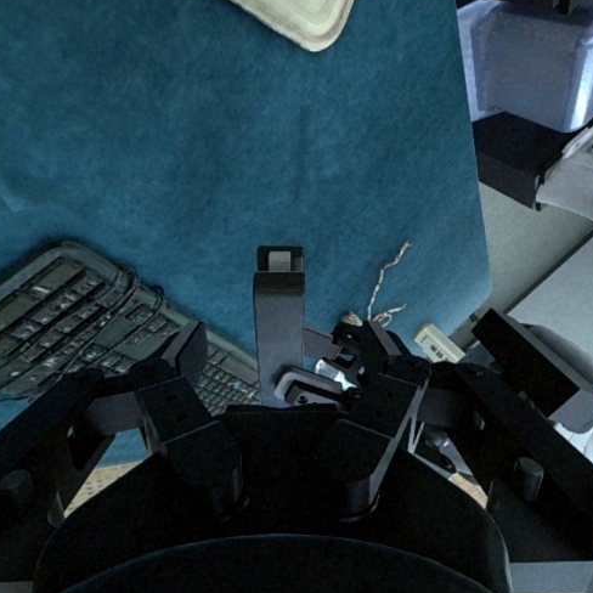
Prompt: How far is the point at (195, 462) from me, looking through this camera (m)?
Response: I'd estimate 0.062 meters.

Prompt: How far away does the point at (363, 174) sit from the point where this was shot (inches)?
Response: I'd estimate 14.9 inches.

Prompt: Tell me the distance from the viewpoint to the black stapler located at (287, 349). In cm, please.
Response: 18.5 centimeters.

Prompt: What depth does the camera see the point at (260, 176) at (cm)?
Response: I'd estimate 30.6 centimeters.

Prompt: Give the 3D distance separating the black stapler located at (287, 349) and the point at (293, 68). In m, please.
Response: It comes to 0.223 meters.

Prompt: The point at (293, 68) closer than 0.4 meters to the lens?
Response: Yes

